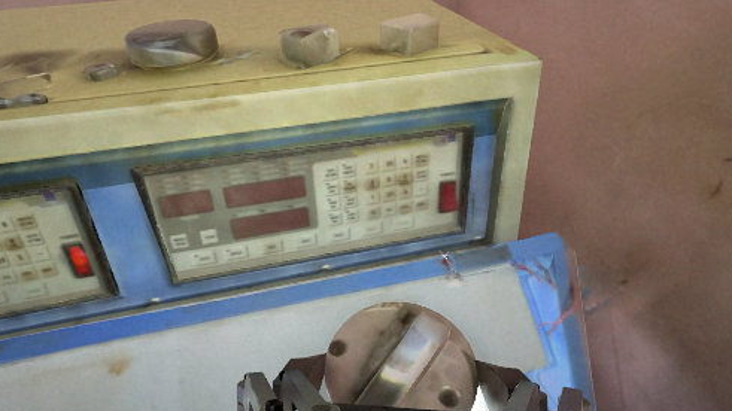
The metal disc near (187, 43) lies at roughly 31 centimetres from the camera.
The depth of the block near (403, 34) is 32 centimetres.
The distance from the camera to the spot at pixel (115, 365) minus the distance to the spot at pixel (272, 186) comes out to -7 centimetres.
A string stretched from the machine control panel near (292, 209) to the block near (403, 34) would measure 16 centimetres.
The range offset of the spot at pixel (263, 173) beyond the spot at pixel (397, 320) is 8 centimetres.
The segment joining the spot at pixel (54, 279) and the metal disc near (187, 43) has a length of 21 centimetres.
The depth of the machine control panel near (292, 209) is 33 centimetres.
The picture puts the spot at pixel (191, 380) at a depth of 25 centimetres.
